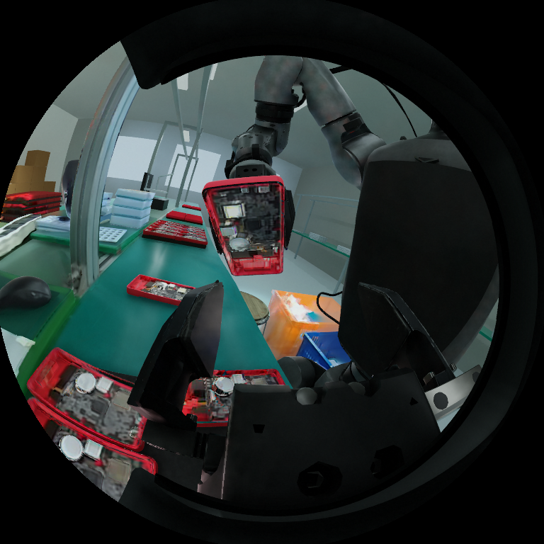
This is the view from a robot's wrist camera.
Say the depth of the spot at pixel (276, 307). Maybe 132 centimeters.
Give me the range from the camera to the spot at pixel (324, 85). I'd estimate 16 centimeters.
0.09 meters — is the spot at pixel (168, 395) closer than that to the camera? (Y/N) Y
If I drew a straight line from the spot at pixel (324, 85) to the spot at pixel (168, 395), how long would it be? Approximately 32 centimeters.
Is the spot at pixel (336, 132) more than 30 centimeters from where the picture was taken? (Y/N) N
